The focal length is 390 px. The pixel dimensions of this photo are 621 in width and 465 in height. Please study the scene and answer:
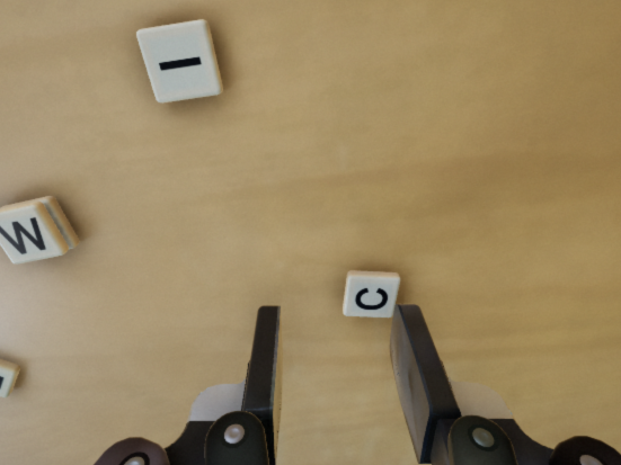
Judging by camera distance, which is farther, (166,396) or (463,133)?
(166,396)

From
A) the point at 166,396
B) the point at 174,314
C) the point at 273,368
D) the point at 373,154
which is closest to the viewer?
the point at 273,368

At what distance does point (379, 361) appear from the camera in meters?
0.16

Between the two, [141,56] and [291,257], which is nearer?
[141,56]

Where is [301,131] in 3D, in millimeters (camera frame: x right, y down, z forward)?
(-3, -30, 115)

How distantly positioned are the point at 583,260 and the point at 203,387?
0.16m

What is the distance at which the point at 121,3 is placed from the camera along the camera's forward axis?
0.318 feet

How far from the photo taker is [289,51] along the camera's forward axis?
0.10 m

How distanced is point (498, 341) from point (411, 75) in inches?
4.42

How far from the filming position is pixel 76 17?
0.10 meters

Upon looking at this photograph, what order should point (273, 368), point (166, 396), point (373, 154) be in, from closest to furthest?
point (273, 368), point (373, 154), point (166, 396)

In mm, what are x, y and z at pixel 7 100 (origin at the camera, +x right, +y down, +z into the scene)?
(-87, -38, 108)

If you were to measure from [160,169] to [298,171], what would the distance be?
4.3cm

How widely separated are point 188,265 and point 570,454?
11.5 centimetres

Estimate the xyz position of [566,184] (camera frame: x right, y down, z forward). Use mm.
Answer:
(82, -16, 125)

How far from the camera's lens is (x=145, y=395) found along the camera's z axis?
171mm

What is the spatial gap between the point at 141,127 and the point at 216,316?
75 millimetres

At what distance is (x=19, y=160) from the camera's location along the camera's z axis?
11.7cm

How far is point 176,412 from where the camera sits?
177 mm

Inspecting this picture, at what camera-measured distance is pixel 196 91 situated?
0.10 metres

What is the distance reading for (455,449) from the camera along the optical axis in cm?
7.8

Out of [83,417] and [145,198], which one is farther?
[83,417]

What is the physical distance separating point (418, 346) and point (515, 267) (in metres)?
0.06
